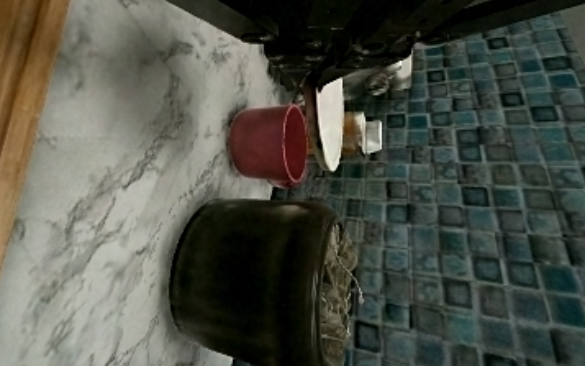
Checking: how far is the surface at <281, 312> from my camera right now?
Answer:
254 mm.
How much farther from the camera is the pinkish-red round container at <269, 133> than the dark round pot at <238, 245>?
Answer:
83 mm.
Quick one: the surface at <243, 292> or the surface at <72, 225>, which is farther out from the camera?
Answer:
The surface at <243, 292>.
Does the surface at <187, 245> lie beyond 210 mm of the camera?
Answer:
Yes.
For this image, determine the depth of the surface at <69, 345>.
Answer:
201 mm.
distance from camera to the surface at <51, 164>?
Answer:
178 mm.
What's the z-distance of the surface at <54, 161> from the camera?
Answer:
180 mm.
